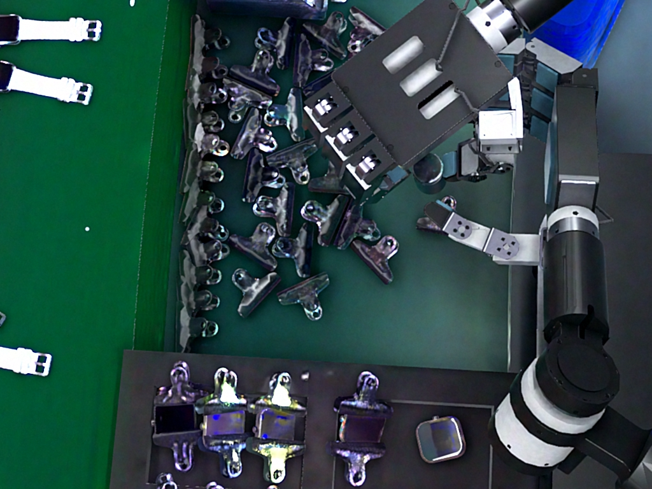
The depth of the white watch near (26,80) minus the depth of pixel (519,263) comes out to 19 centimetres.
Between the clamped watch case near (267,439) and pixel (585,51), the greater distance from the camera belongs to pixel (585,51).
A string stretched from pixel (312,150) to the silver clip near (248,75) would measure 10 centimetres.
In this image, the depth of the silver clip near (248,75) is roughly 136 centimetres.
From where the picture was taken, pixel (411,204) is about 133 centimetres away.
